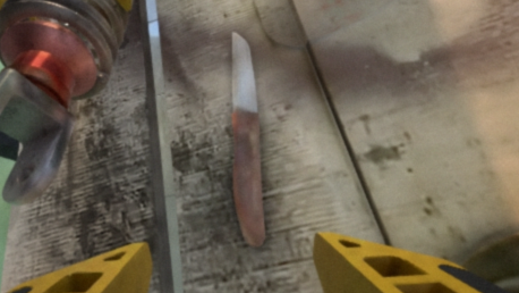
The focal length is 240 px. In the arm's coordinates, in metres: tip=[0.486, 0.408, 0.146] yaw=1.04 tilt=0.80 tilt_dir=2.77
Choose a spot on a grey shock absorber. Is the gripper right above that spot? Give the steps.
Grey shock absorber: at (40, 64)
Where the gripper would land: (250, 244)
Error right in the image ≈ -0.078 m
Error up in the image ≈ 0.082 m
Image right, in the arm's axes = (cos(yaw), sin(yaw)) = (cos(1.04), sin(1.04)) = (0.506, 0.862)
Image up, in the arm's axes = (-sin(yaw), cos(yaw)) = (-0.862, 0.506)
Move = error right × image right + error up × image up = -0.078 × (0.506, 0.862) + 0.082 × (-0.862, 0.506) = (-0.110, -0.026) m
Target = tip + move = (0.486, 0.408) + (-0.110, -0.026) = (0.376, 0.382) m
Distance to move = √((-0.110)² + (-0.026)²) = 0.113 m
Lined up (within 0.02 m)? 0.113 ≥ 0.02, so no
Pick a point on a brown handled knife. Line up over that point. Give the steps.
Brown handled knife: at (247, 116)
Where the gripper would land: (250, 244)
Error right in the image ≈ 0.007 m
Error up in the image ≈ 0.092 m
Image right, in the arm's axes = (cos(yaw), sin(yaw)) = (cos(1.04), sin(1.04)) = (0.506, 0.862)
Image up, in the arm's axes = (-sin(yaw), cos(yaw)) = (-0.862, 0.506)
Move = error right × image right + error up × image up = 0.007 × (0.506, 0.862) + 0.092 × (-0.862, 0.506) = (-0.076, 0.053) m
Target = tip + move = (0.486, 0.408) + (-0.076, 0.053) = (0.410, 0.461) m
Distance to move = √((-0.076)² + 0.053²) = 0.093 m
Lined up to begin with (within 0.02 m)? 0.093 ≥ 0.02, so no
